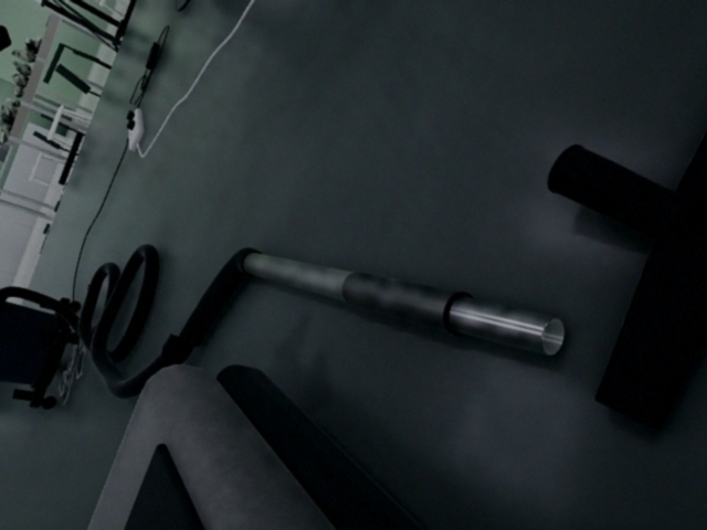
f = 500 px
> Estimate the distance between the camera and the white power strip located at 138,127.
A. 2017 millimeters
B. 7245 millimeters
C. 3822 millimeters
A
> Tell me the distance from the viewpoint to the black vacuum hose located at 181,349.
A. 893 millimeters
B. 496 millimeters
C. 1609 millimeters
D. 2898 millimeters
A
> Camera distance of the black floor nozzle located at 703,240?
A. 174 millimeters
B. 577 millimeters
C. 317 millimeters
C
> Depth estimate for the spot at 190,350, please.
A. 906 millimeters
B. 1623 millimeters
A
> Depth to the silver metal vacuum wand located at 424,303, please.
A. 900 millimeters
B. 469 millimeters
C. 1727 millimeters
B
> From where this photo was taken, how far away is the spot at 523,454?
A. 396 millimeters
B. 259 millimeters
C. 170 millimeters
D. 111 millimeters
A
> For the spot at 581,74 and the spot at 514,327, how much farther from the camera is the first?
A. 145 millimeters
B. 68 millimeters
B
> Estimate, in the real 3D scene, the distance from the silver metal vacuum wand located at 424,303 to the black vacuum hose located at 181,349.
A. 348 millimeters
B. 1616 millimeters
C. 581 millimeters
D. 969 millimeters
C
